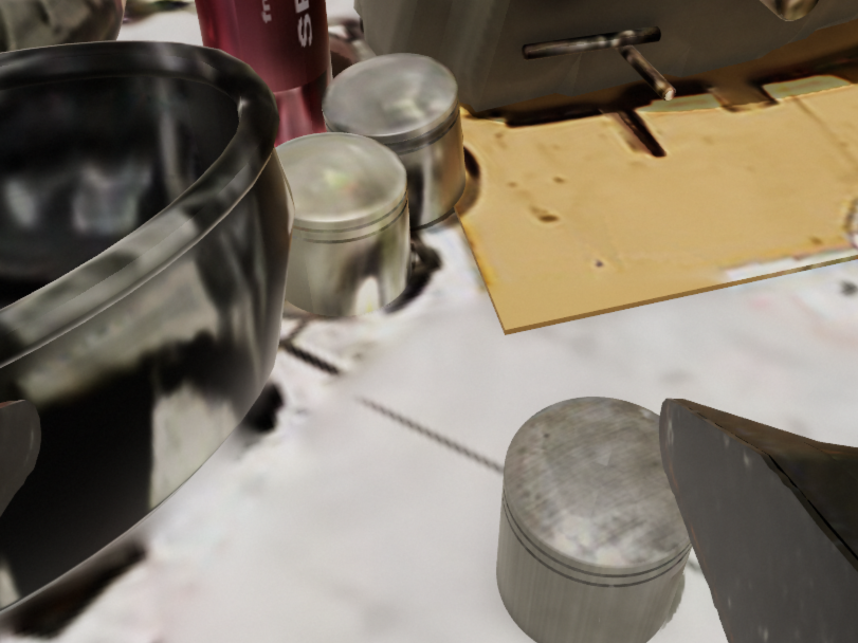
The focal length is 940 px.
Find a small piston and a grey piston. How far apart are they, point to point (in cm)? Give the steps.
Small piston: at (378, 104), depth: about 37.9 cm
Grey piston: at (578, 581), depth: about 24.2 cm
Gap across the image: about 16.1 cm
Depth gap = 37.9 - 24.2 = 13.7 cm
Distance = sqrt(gap across the image^2 + depth gap^2) = sqrt(16.1^2 + 13.7^2) = 21.1 cm
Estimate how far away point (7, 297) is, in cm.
33.5
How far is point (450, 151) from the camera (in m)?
0.392
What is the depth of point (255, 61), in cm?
40.1
